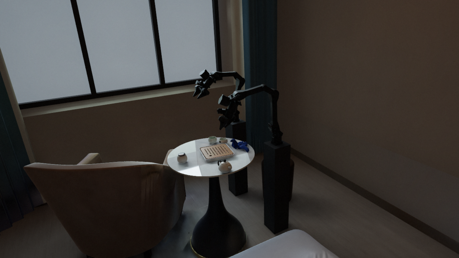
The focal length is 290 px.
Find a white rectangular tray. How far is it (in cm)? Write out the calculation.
Pixel: (214, 158)
Edge pixels: (202, 155), (231, 149)
Span in pixels = sqrt((231 - 202)^2 + (155 - 149)^2) = 30 px
Real span: about 20.9 cm
Depth = focal length * real span / span in pixels = 290 * 20.9 / 30 = 202.0 cm
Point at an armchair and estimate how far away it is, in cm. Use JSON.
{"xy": [98, 204], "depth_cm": 169.3}
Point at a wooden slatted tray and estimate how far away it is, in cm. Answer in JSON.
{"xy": [213, 155], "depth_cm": 190.4}
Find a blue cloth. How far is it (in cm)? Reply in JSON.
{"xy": [242, 144], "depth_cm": 205.9}
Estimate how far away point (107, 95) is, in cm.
310.8
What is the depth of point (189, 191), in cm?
290.2
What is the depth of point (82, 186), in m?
1.621
